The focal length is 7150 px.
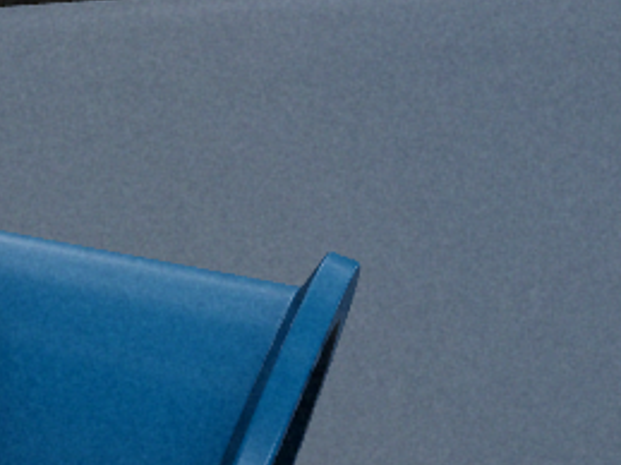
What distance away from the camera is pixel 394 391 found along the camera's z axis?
1542 millimetres

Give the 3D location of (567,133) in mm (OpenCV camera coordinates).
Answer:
(57, -22, 1602)

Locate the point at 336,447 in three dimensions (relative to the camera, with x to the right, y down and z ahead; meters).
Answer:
(0.006, 0.046, 1.529)

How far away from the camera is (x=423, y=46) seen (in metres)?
1.62

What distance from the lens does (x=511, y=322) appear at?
156.0 centimetres

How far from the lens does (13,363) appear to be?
1.851 feet

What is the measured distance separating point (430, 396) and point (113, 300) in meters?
0.97

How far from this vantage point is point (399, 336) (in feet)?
5.10

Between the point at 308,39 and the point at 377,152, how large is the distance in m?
0.04

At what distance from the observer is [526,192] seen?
5.209ft

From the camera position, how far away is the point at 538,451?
153.4cm

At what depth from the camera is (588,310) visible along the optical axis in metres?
1.56

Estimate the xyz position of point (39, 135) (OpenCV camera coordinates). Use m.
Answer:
(-0.060, -0.022, 1.585)

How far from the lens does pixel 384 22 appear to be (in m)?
1.62
